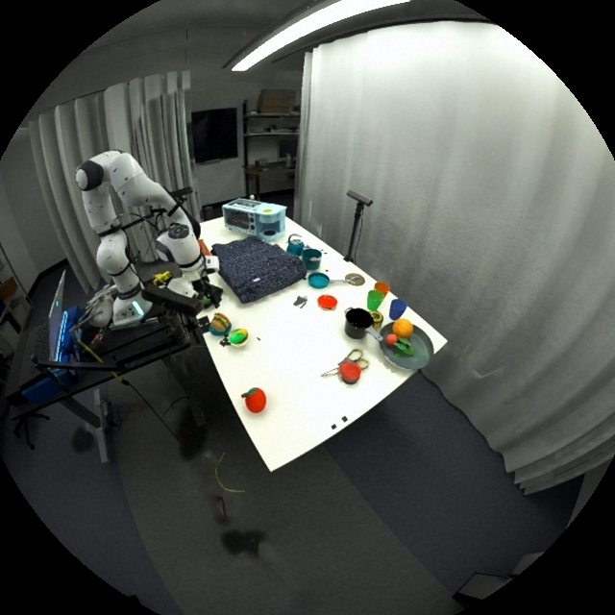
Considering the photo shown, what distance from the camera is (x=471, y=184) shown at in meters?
0.89

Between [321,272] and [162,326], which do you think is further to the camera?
[321,272]

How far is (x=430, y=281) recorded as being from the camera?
1.35m

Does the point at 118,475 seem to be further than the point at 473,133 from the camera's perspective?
Yes

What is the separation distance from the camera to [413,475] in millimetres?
1127

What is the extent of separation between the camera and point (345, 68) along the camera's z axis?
1.11 meters

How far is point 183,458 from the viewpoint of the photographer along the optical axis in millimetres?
1138

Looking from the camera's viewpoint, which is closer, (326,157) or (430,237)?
(430,237)

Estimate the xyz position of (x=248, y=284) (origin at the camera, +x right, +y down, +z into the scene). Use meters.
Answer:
(-0.268, -0.102, 1.038)

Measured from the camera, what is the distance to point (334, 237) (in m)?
2.13

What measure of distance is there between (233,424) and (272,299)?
0.91 metres

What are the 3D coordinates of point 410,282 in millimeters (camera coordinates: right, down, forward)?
(728, -173, 1542)

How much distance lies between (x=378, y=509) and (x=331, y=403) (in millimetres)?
968

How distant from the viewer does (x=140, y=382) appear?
1.48m

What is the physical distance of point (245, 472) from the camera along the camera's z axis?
3.742ft

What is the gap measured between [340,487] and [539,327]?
144.2 cm

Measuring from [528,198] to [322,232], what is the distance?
6.034 ft
